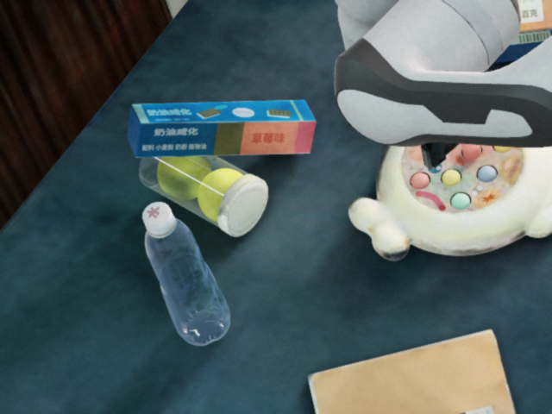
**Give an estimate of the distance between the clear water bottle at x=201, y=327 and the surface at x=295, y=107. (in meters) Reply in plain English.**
Around 0.30 m, point to point.

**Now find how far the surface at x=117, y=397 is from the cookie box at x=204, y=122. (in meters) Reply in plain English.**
Roughly 0.33 m in a straight line.

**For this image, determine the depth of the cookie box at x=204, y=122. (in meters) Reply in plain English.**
Maybe 2.24 m.

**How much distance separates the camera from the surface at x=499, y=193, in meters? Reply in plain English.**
It's about 2.19 m away.

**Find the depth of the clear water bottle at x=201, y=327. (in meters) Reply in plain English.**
Looks like 2.17 m.

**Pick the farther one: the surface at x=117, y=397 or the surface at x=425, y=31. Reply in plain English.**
The surface at x=117, y=397 is more distant.

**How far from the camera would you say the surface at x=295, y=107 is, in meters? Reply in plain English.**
About 2.30 m from the camera.

